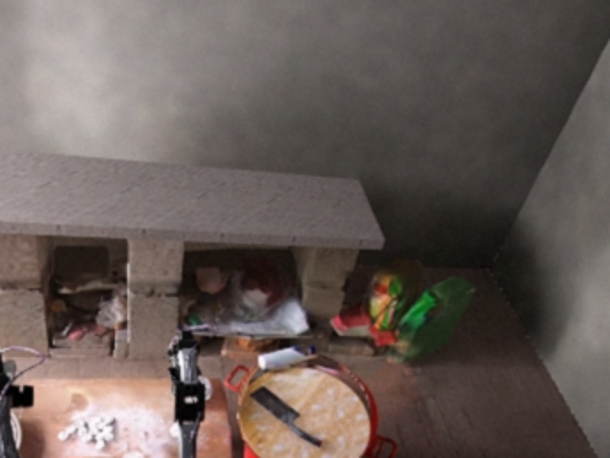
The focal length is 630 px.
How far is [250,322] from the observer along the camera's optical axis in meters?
2.812

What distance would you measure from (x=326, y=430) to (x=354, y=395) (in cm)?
19.8

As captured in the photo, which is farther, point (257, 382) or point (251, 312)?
point (251, 312)

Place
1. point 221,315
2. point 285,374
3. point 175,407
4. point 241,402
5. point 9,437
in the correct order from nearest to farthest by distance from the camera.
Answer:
point 9,437 → point 175,407 → point 241,402 → point 285,374 → point 221,315

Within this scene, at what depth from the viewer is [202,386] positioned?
6.392 ft

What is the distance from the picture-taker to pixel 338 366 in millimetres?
2301

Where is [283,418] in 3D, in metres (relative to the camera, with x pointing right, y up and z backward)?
(-0.074, -0.620, -2.036)

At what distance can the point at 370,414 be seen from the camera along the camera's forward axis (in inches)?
84.23

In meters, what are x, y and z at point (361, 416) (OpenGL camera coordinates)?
(0.191, -0.641, -2.110)

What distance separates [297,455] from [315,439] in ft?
0.256

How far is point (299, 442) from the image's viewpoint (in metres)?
1.975

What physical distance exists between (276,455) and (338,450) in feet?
0.678

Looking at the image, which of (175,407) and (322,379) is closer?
(175,407)

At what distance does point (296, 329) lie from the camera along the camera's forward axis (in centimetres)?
283.7

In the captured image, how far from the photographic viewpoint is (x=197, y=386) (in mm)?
1945

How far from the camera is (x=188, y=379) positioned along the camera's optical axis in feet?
6.469

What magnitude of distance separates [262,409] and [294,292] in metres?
0.945
